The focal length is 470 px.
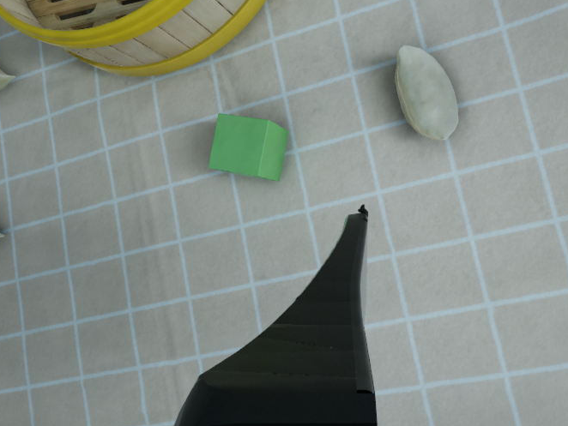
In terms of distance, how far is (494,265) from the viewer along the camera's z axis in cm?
26.0

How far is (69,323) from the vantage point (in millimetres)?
369

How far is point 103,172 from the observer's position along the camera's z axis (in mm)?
364

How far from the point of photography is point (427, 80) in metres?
0.261

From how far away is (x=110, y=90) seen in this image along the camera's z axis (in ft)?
1.192

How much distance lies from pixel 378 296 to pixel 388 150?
0.295ft

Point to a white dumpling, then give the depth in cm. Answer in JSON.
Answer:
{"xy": [435, 95], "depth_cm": 26.0}

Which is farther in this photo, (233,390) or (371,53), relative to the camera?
(371,53)

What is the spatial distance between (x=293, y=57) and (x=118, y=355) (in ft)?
0.783

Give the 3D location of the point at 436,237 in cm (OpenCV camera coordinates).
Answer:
(9.1, 1.4, 27.3)

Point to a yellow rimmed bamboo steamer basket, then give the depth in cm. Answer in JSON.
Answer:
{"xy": [172, 27], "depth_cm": 29.7}

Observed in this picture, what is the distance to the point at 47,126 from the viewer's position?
385mm

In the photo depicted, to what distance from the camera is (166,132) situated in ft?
1.128

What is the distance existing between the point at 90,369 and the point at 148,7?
0.820ft

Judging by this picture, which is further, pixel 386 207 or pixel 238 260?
pixel 238 260

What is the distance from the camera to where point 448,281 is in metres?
0.269

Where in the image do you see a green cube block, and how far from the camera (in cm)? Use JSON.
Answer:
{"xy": [253, 143], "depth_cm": 28.3}

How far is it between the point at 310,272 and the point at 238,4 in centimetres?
18.1

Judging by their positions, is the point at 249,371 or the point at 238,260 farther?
the point at 238,260

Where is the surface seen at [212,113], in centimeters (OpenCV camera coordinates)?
(-4.8, -6.9, 33.2)
